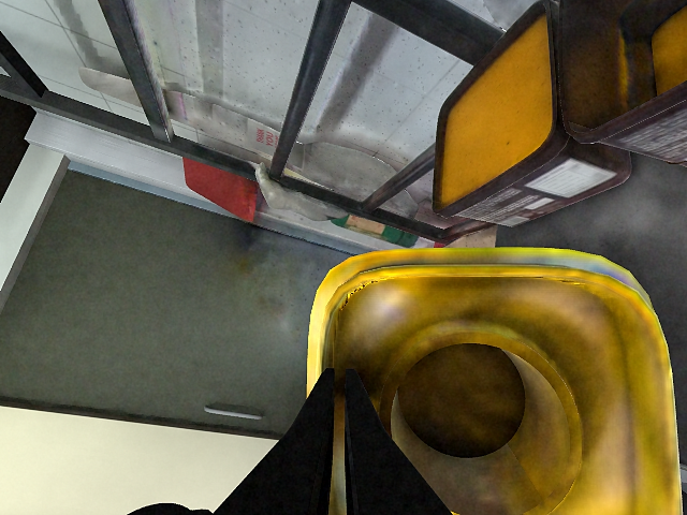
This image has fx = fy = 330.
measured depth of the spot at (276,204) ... 0.985 m.
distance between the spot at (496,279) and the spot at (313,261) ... 1.609 m.
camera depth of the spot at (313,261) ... 1.702 m.
